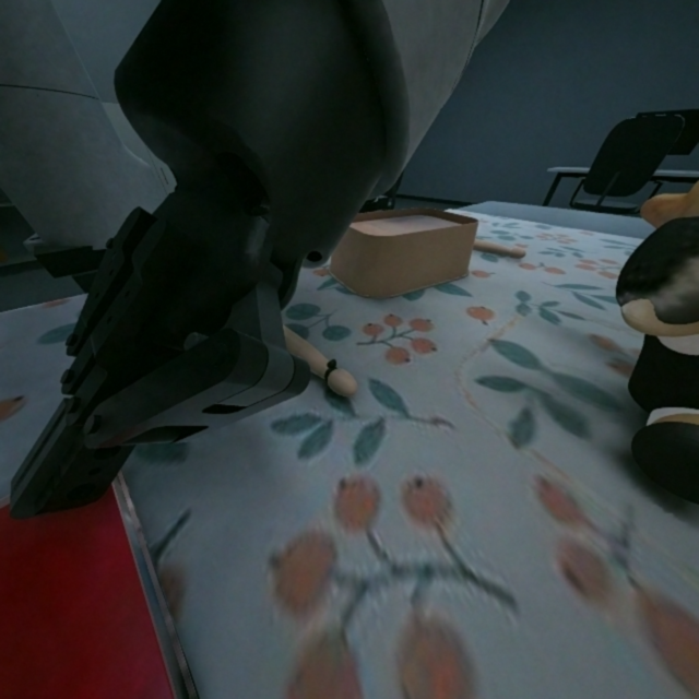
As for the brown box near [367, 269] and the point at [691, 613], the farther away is the brown box near [367, 269].
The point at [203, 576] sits 3 inches from the camera.
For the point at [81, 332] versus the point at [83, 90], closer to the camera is the point at [81, 332].
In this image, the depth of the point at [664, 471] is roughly 4 inches.
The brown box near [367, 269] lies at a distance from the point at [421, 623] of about 9 inches.
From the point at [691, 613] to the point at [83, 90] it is 22 inches.
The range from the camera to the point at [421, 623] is 3 inches.
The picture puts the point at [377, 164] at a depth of 3 inches.
